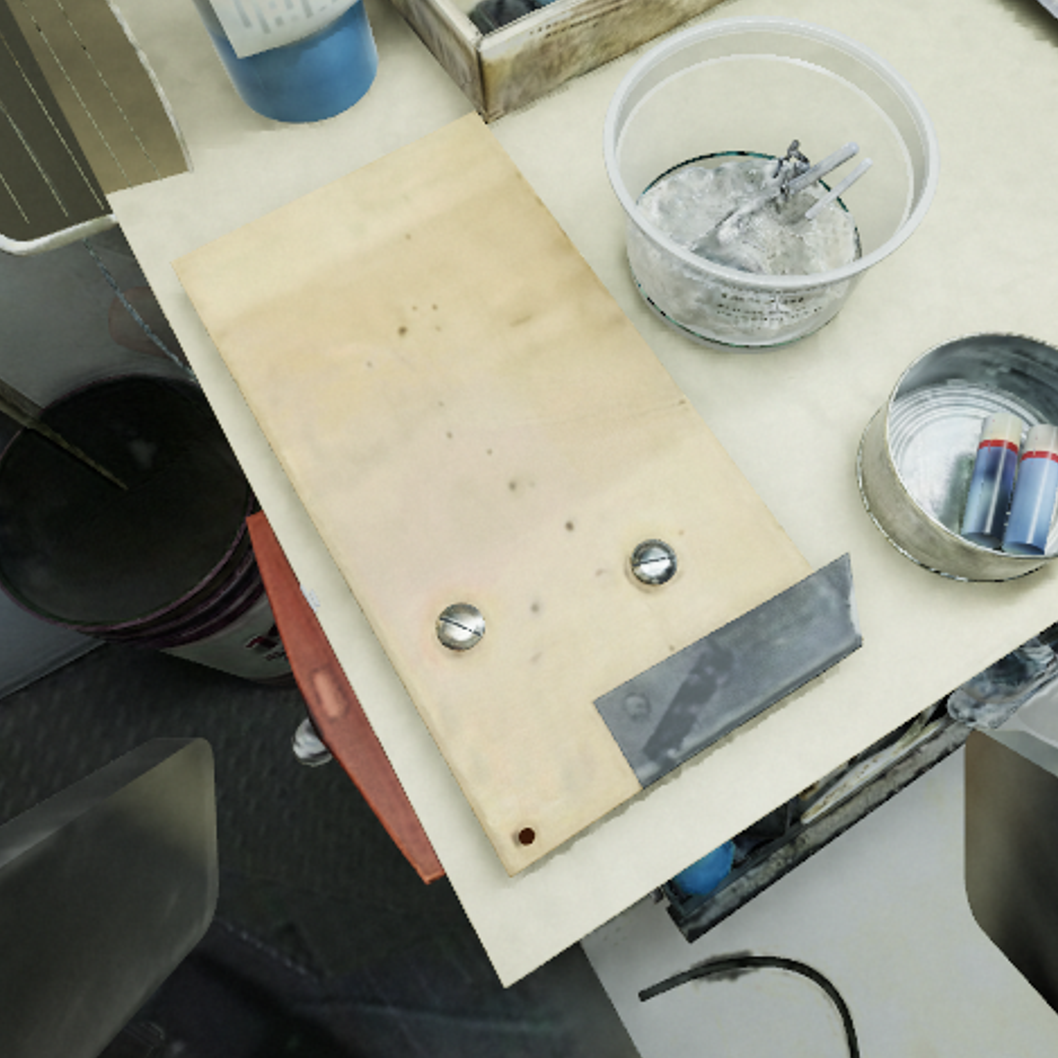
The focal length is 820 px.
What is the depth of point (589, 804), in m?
0.258
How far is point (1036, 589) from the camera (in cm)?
30.1
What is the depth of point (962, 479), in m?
0.311
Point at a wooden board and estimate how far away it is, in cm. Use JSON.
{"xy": [544, 436], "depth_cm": 29.7}
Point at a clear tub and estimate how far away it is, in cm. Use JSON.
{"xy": [768, 159], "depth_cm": 35.3}
